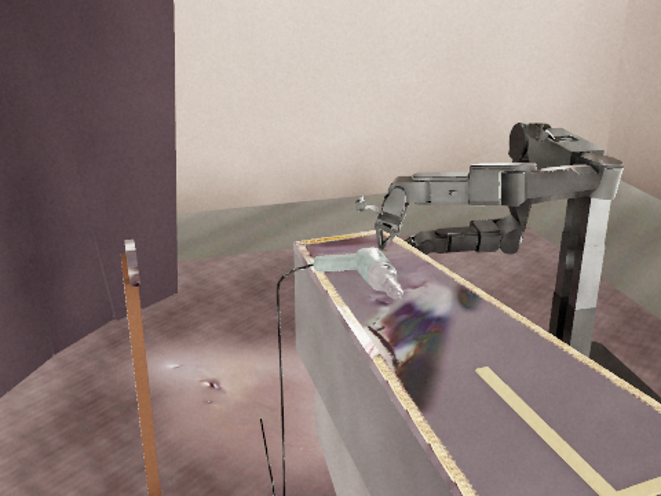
camera-to-power drill @ [378, 274] distance: 1.92 metres
camera depth of point [346, 284]: 1.99 metres
point [641, 463] z distance from camera: 1.35 metres
